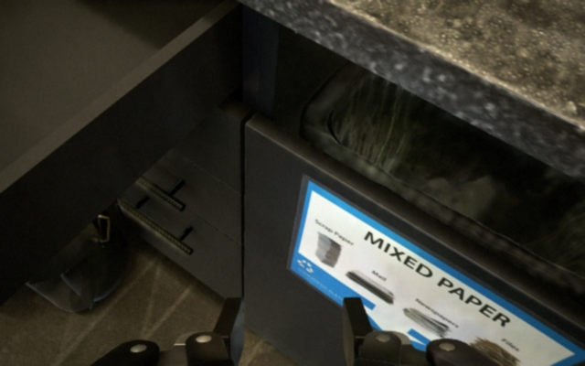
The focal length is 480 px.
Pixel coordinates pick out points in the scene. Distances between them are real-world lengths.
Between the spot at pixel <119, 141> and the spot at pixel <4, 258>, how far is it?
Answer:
0.107 meters or so.
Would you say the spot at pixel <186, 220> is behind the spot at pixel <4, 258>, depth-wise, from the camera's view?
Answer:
yes
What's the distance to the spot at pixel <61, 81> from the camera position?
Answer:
Somewhere near 0.437 meters.
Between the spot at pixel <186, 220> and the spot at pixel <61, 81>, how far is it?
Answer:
Best guess: 0.366 meters.
